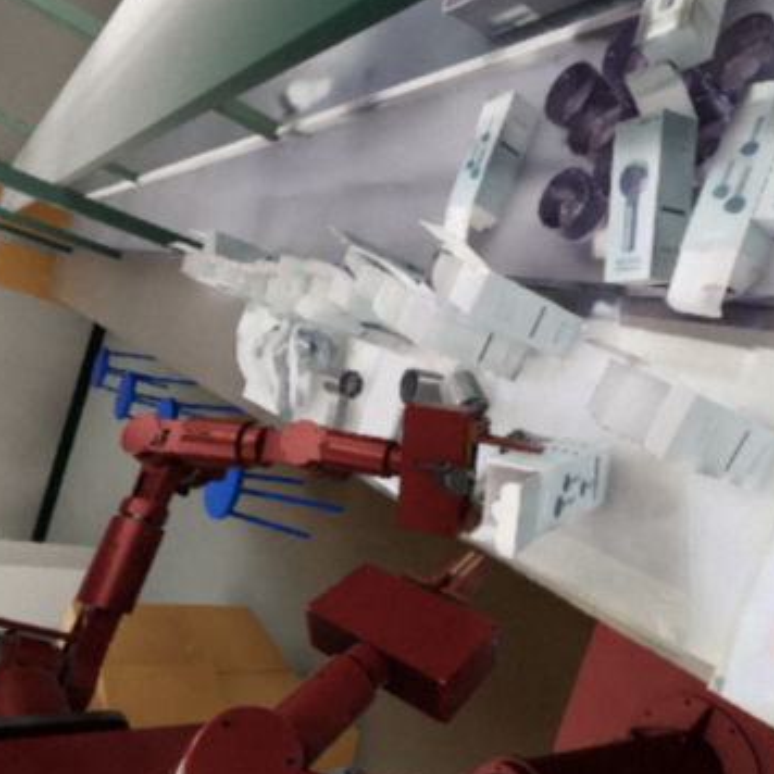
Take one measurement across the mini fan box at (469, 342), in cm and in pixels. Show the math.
Real size ≈ 21.8 cm
Edges: (387, 295), (519, 371)
Size in the image = sqrt((519 - 387)^2 + (371 - 295)^2) = 152 px
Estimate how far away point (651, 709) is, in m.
1.191
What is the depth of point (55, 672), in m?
0.776
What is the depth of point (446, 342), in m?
0.820
